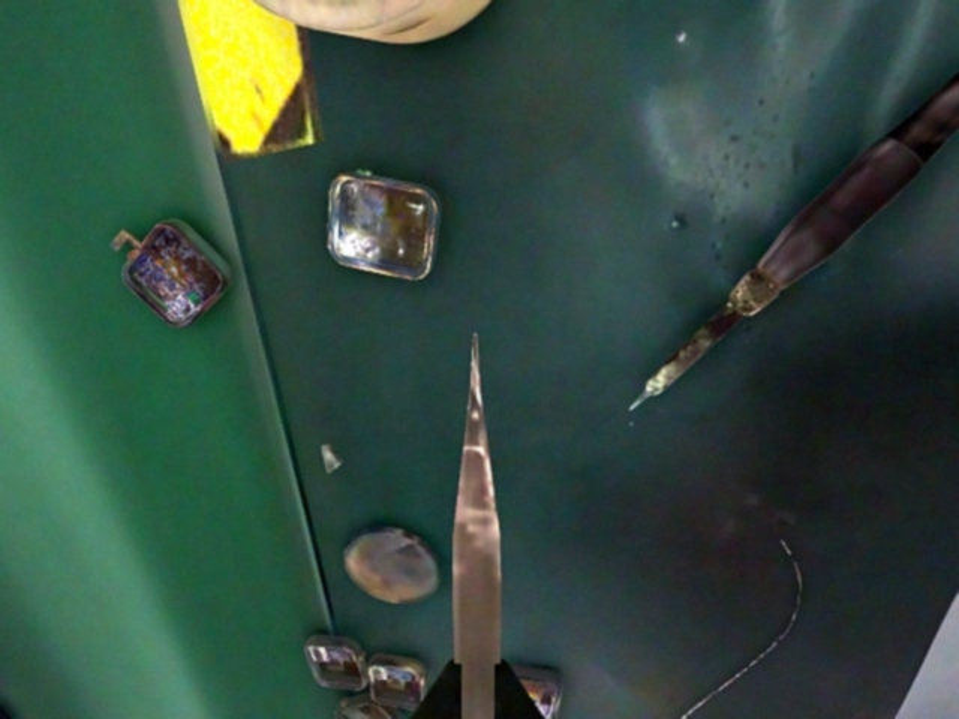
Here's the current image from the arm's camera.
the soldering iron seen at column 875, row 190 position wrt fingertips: Right by 12.5 cm, then up by 12.5 cm, then forward by 5.8 cm.
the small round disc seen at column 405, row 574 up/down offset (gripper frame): Down by 6.8 cm.
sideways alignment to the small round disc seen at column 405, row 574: Left by 4.1 cm.
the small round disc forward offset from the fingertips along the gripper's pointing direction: 16.5 cm.
